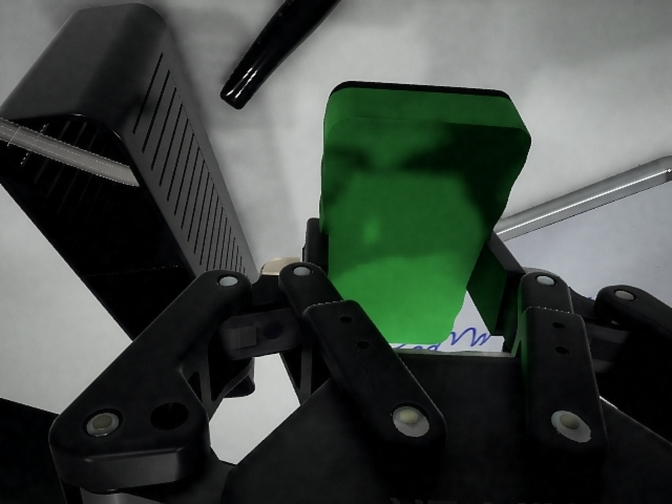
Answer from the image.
(1) Please compute the straight-line distance between the clear spoon at (x=106, y=168) and the green eraser at (x=410, y=248). [millimetres] Leave out the unit.
Solution: 165
(2) Depth reading at the clear spoon at (x=106, y=168) (millimetres)? Leave out the unit.
Solution: 238
(3) 390 mm — is the black spoon at (x=259, y=68) closer than that to the camera?
Solution: yes
(4) what depth is point (x=659, y=312) at
[millimetres] Leave out the unit.
Solution: 115
(5) Please compute the straight-line distance between point (x=524, y=333) and the black spoon at (x=259, y=68). [millimetres] Leave out the unit.
Solution: 236
(6) Does the green eraser at (x=410, y=248) lie farther from the camera than point (x=511, y=138)?
Solution: yes
(7) From this vantage point, how far off is point (x=249, y=244) (millimetres)? Leave out the unit.
Solution: 413
(8) Is the gap between the camera and point (x=166, y=290) smaller than 190 mm?
Solution: no
